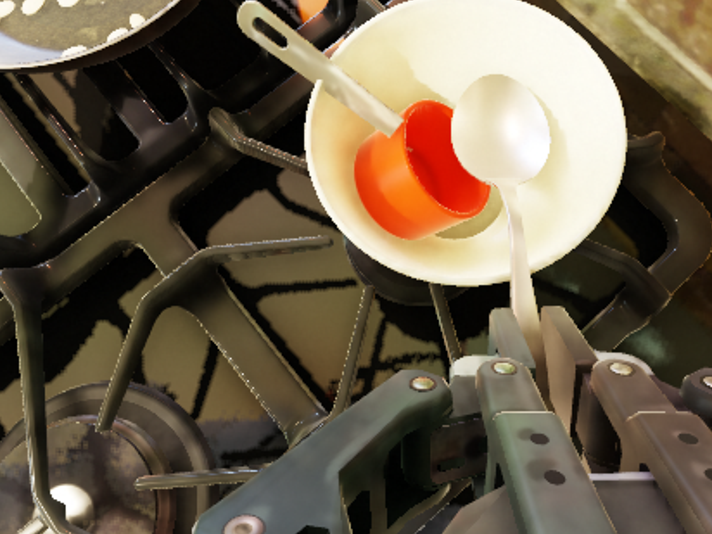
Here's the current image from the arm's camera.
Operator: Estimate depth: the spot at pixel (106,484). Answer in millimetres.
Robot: 277
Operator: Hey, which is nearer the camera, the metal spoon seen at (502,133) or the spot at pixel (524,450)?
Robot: spot at pixel (524,450)
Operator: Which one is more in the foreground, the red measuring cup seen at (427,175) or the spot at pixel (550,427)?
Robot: spot at pixel (550,427)
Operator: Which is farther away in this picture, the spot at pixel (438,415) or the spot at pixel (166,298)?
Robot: spot at pixel (166,298)
